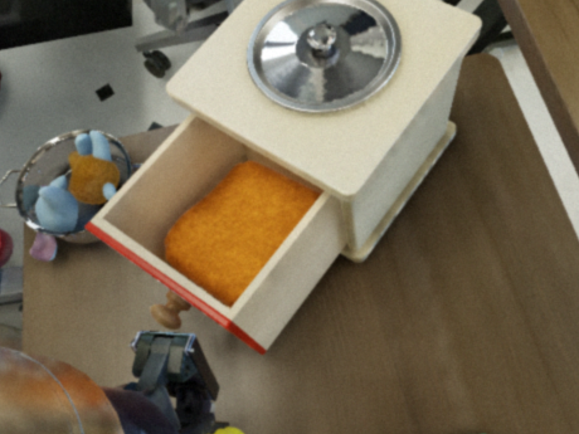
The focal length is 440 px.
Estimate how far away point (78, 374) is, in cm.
13.1
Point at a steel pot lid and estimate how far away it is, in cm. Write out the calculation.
Pixel: (301, 42)
Edge pixels: (247, 51), (401, 51)
Size in the image = 401 - 247 = 154 px
Actual size ≈ 9.7 cm
Depth = focal length * actual size / size in the image = 440 * 9.7 / 154 = 27.7 cm
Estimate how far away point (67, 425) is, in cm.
10.6
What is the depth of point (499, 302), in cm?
33.3
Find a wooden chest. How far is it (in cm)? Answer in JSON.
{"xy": [327, 157], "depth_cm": 25.4}
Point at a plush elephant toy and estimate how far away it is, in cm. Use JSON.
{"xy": [56, 214], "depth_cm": 35.0}
